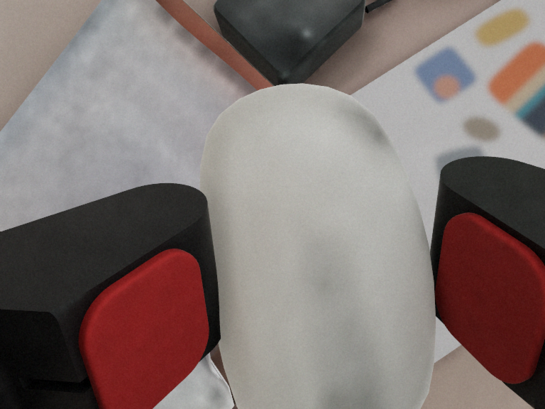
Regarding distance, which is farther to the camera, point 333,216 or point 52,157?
point 52,157

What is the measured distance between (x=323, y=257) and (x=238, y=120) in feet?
0.135

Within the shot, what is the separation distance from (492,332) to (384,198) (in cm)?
3.9

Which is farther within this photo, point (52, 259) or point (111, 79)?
point (111, 79)

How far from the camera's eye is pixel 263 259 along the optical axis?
0.119 metres

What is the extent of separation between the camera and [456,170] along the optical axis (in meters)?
0.123

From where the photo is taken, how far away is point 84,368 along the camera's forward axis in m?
0.093

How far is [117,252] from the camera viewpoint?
0.326ft

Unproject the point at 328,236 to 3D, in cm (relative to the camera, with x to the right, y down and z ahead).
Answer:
(1.3, 0.8, 12.1)

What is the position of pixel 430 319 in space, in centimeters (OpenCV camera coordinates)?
(3.9, 2.9, 12.5)

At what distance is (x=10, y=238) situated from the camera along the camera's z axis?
10.6 cm

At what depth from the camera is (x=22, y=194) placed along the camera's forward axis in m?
0.276

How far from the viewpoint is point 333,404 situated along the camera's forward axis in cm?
11.8

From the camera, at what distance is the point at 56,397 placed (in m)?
0.097

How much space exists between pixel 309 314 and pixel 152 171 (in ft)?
0.556

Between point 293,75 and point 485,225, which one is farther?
point 293,75

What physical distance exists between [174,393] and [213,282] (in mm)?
163

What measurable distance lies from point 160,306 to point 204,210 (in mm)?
23

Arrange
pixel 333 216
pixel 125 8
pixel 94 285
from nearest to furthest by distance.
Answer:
pixel 94 285 → pixel 333 216 → pixel 125 8

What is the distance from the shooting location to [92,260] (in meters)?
0.097

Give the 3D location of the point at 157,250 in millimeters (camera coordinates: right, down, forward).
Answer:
(-23, 9, 101)

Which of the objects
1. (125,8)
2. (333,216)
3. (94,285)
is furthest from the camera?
(125,8)

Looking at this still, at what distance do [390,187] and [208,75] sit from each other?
0.539ft
